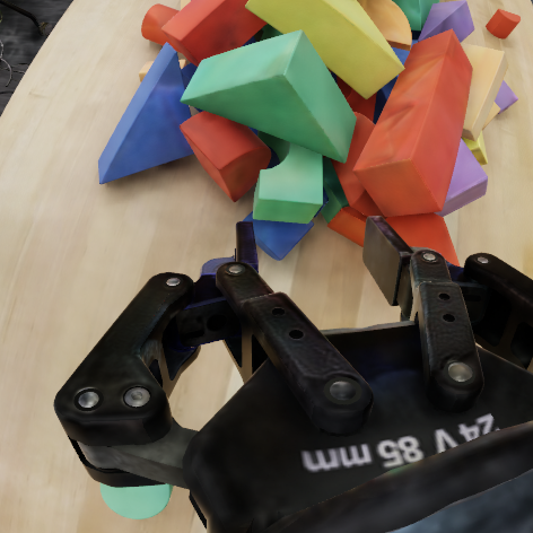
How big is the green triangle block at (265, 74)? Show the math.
Actual size ≈ 8.9 cm
Edge pixels: (213, 55), (351, 107)
Size in pixels = sqrt((351 - 213)^2 + (107 - 55)^2) = 147 px
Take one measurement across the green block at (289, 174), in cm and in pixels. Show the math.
Actual size ≈ 5.0 cm
Edge pixels: (286, 222), (291, 143)
Size in pixels = sqrt((291 - 286)^2 + (222 - 143)^2) = 79 px
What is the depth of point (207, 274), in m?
0.124
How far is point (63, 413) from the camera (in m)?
0.064
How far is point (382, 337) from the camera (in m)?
0.088
